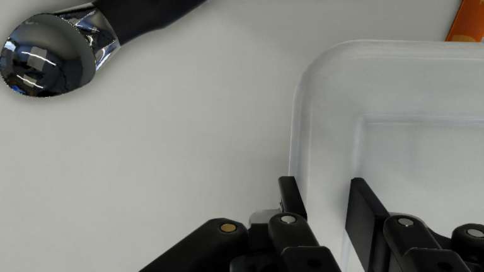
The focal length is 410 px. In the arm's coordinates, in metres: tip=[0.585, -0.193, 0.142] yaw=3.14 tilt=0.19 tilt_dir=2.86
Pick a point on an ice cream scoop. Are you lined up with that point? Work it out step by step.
Ice cream scoop: pixel (48, 50)
Where the gripper would land: (256, 117)
Error right in the image ≈ -0.127 m
Error up in the image ≈ 0.046 m
Image right, in the arm's axes = (cos(yaw), sin(yaw)) = (cos(3.14), sin(3.14)) = (-1.000, 0.002)
Image up, in the arm's axes = (-sin(yaw), cos(yaw)) = (-0.002, -1.000)
Move = error right × image right + error up × image up = -0.127 × (-1.000, 0.002) + 0.046 × (-0.002, -1.000) = (0.127, -0.046) m
New position = tip + move = (0.585, -0.193) + (0.127, -0.046) = (0.712, -0.239) m
Length of the move = √(0.127² + (-0.046)²) = 0.135 m
Lined up (within 0.02 m)? 0.135 ≥ 0.02, so no
